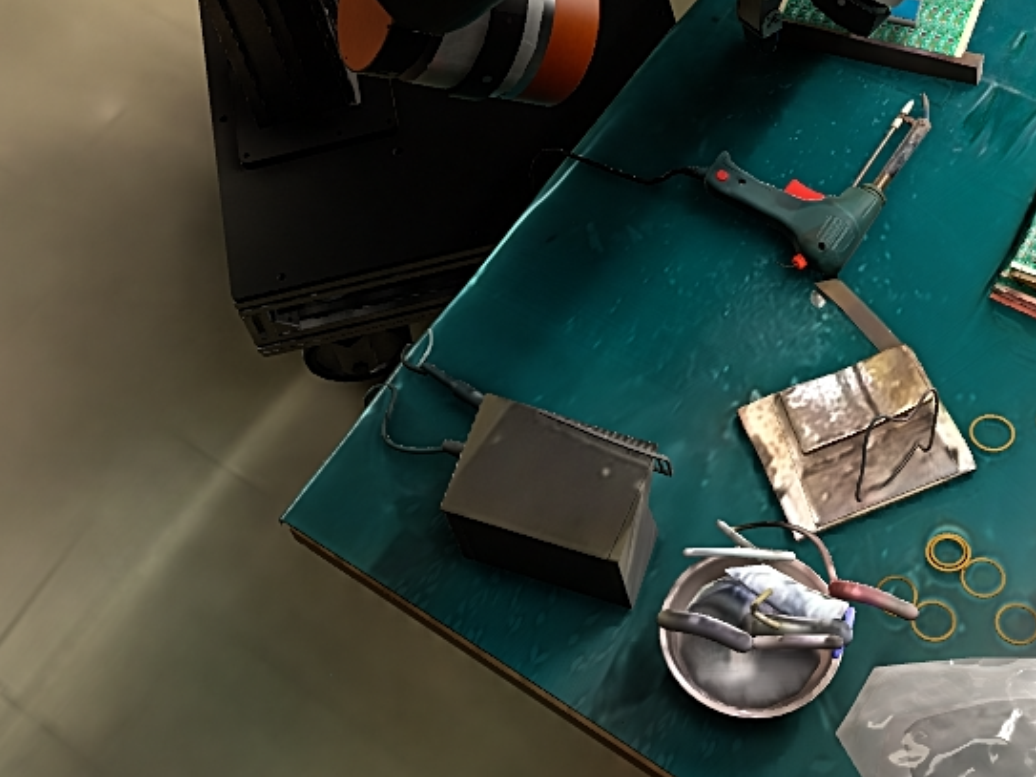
Prompt: Estimate the black soldering station's real width, not how big it looks in the image. In m, please.
Response: 0.17

